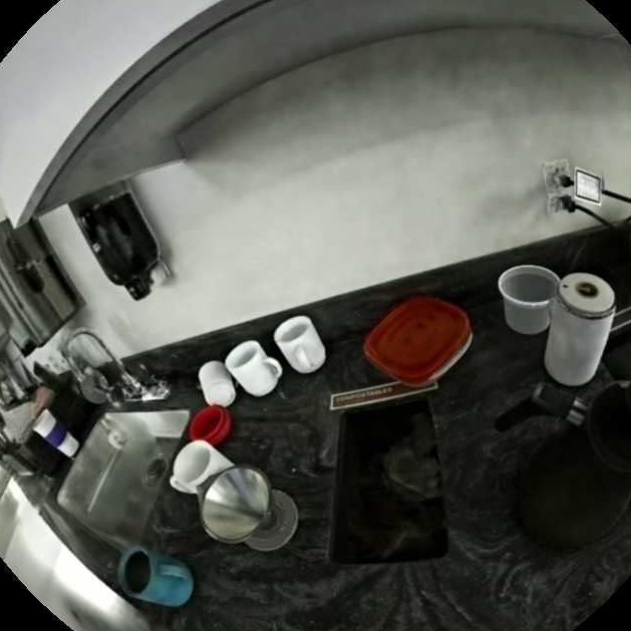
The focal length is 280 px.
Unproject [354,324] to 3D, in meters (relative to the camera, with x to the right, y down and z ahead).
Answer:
(0.078, 0.018, 0.555)

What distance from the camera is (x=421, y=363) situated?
0.384 meters

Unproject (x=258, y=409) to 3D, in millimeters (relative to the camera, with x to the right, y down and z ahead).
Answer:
(-111, 182, 517)

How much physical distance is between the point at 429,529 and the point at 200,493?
0.447 m

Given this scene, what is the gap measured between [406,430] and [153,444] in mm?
781

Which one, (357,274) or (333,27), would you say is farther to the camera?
(357,274)

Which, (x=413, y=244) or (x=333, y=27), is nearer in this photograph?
(x=333, y=27)

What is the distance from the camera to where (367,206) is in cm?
43.8

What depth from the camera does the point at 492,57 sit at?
0.794 ft

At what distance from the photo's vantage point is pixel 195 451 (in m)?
0.383

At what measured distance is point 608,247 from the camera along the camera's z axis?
0.355 metres

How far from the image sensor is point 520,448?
0.259 metres

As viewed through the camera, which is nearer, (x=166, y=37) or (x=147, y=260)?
(x=166, y=37)

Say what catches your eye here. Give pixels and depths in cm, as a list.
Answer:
- wall dispenser (99,211): 37.5 cm
- metal filter cone (241,507): 31.6 cm
- blue mug (168,577): 21.8 cm
- black dish rack (65,401): 69.3 cm
- white canister (570,361): 25.7 cm

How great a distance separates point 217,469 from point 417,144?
0.573 m

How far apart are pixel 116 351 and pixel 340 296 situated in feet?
2.536

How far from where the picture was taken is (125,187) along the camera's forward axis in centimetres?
41.7

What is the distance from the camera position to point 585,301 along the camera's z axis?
221mm
